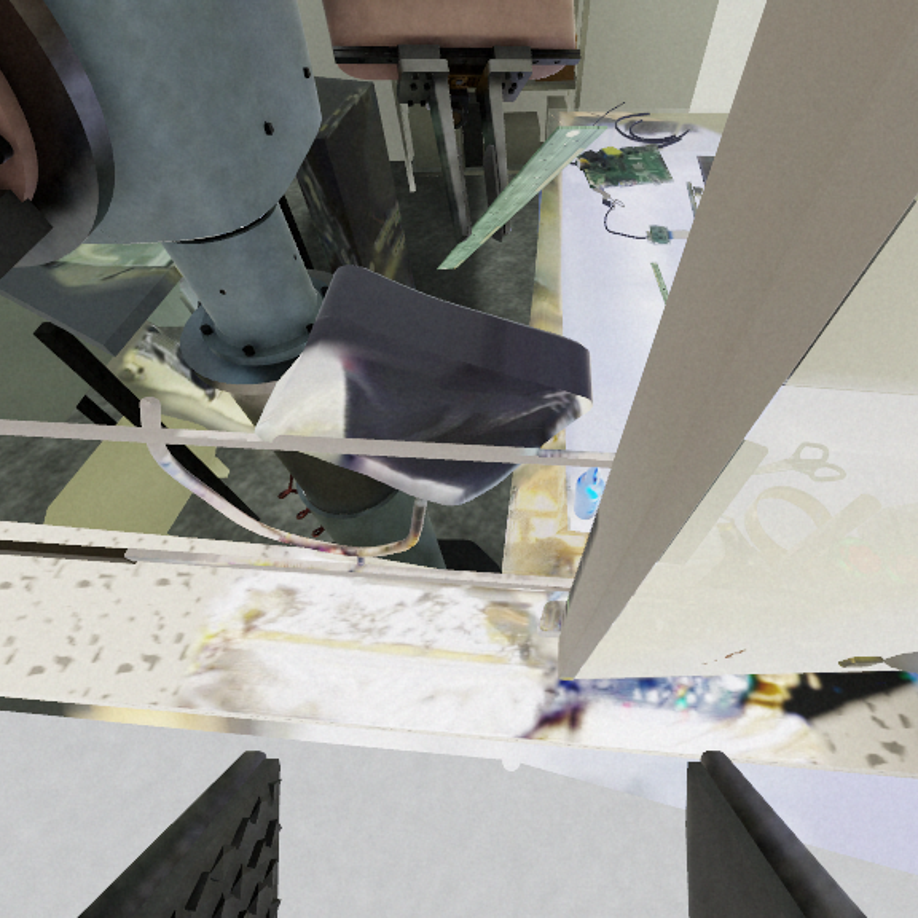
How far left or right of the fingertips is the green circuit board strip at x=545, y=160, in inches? My estimate is 0.8 inches to the right.
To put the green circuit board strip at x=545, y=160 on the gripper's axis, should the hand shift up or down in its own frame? It's up.
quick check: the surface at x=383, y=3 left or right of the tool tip Hmm, left.
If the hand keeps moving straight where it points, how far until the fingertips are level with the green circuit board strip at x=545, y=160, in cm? 11.2 centimeters from the fingertips.
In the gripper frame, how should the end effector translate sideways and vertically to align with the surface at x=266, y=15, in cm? Go 14.8 centimeters to the left and 34.7 centimeters up.
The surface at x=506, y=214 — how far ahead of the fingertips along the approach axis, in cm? 19.0 centimeters or so.
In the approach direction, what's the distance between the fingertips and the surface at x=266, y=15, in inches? 8.2 inches from the fingertips.
